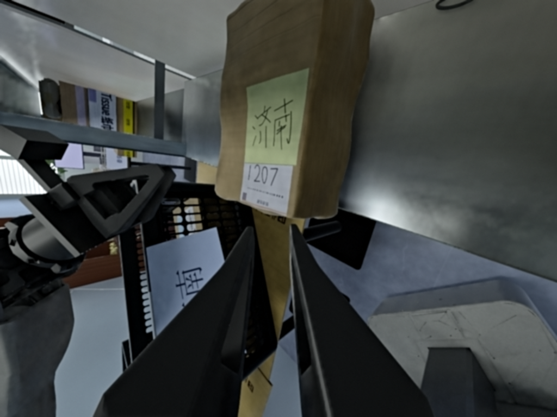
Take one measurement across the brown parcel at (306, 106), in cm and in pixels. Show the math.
Physical span ≈ 15.4 cm
Opposite edges: (219, 99), (353, 111)
Span in pixels = √((353 − 219)² + (111 − 99)²) = 135 px
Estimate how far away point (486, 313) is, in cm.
58.4
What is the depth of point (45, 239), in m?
0.20
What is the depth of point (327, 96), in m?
0.17
